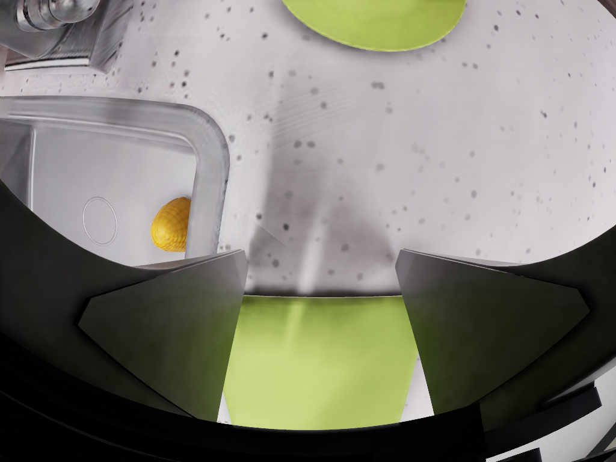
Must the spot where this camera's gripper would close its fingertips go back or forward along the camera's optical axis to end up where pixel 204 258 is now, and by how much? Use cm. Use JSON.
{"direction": "back", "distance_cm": 4.2}

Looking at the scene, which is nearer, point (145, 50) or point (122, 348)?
point (122, 348)

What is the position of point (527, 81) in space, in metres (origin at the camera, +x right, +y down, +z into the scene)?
(0.111, -0.075, 0.105)

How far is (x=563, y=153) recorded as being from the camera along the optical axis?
4.46 inches

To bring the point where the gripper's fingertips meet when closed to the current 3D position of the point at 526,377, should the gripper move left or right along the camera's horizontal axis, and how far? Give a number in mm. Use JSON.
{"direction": "right", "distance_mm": 37}

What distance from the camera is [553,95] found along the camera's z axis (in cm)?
10.6

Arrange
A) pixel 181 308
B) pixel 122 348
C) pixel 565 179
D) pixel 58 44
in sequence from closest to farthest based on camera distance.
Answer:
pixel 122 348
pixel 181 308
pixel 58 44
pixel 565 179

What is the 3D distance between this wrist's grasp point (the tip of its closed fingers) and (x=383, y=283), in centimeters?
3.3

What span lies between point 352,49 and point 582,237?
17.0 centimetres

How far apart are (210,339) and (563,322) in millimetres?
85

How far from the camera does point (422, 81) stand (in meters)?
0.109

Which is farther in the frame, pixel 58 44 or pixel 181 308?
pixel 58 44

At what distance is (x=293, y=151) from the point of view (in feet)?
0.389

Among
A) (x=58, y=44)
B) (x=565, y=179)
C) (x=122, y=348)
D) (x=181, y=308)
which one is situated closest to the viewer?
(x=122, y=348)

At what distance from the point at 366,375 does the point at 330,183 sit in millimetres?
97

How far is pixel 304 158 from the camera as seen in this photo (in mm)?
119

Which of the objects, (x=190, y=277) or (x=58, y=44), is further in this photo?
(x=58, y=44)

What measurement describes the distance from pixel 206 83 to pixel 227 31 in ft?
0.085

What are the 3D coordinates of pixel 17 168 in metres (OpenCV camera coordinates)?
(-0.263, -0.056, 0.168)

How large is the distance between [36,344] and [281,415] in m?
0.155

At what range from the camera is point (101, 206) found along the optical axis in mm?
193

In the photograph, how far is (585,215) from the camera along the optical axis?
0.121m

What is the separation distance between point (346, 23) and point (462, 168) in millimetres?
80

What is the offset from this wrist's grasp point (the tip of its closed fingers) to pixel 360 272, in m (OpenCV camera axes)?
(0.017, 0.007, 0.008)

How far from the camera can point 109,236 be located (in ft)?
0.653

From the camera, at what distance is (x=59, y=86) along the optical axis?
0.109 m

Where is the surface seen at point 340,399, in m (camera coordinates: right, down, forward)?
(0.018, 0.092, 0.141)
